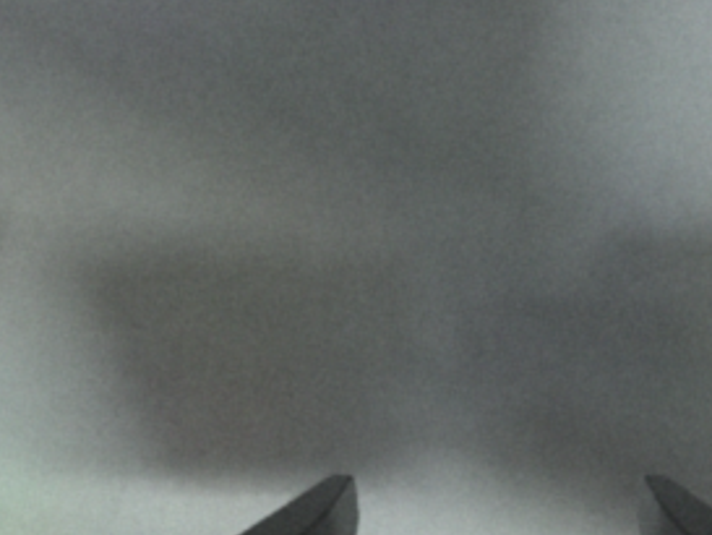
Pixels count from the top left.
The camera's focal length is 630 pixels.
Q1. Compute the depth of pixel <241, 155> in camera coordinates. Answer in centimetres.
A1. Roughly 12.6 cm.

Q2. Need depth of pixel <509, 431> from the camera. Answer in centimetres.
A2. Roughly 14.2 cm.

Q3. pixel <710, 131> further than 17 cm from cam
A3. Nope.

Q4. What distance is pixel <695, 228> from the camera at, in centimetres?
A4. Roughly 11.4 cm.

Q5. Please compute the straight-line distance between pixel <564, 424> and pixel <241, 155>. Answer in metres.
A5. Roughly 0.088 m.

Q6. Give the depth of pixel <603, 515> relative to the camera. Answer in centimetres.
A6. Roughly 14.8 cm.

